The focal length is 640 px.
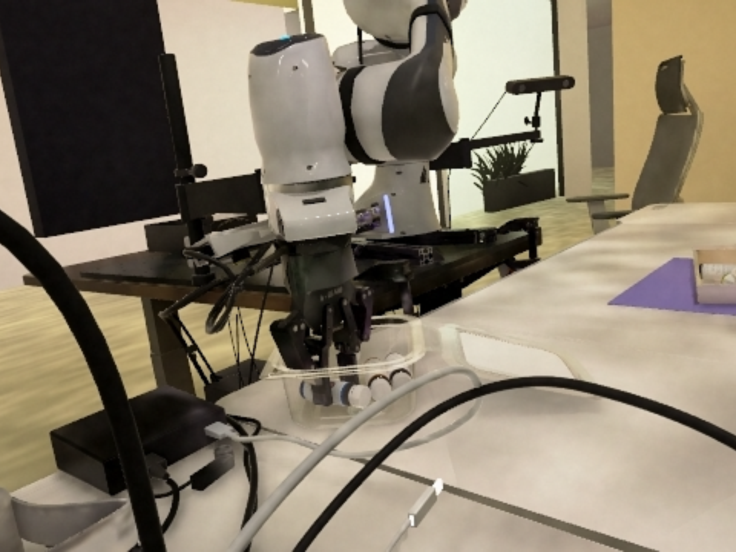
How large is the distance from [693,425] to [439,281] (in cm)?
84.1

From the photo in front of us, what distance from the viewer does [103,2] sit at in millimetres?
1999

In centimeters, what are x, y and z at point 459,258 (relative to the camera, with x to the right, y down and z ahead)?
(17.2, -3.3, 119.9)

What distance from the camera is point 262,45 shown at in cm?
57.3

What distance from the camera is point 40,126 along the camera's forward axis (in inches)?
73.77

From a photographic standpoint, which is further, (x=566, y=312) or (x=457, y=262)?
(x=457, y=262)

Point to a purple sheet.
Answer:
(660,285)

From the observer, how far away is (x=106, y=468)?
0.521 metres

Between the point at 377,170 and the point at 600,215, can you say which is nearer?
the point at 377,170

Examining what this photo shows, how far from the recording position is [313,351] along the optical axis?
2.106 ft

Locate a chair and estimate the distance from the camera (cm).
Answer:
(601, 216), 218.0 cm

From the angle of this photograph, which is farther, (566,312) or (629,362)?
(566,312)

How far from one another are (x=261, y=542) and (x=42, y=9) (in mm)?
1917

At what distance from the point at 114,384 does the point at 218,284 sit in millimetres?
1052

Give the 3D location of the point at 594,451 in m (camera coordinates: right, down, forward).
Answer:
(0.184, 0.143, 0.518)

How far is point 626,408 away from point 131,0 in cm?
205.6

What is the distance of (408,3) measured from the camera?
70.9 centimetres

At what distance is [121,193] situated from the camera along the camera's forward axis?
207.9 centimetres

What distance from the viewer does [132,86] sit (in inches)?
82.23
